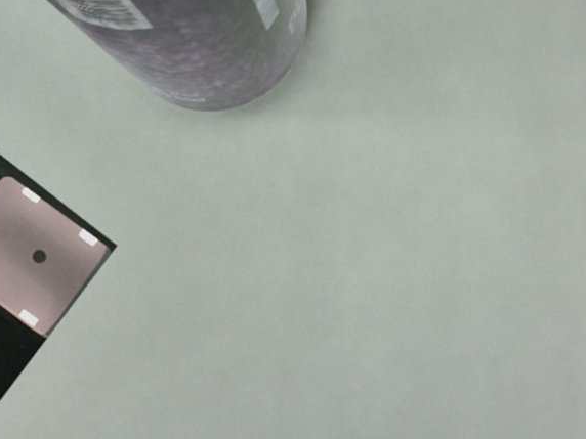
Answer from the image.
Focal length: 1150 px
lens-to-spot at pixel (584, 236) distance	13.2 inches
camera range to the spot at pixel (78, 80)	13.7 inches
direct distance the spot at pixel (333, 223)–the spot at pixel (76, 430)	3.9 inches
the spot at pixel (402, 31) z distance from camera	13.5 inches
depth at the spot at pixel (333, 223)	13.4 inches
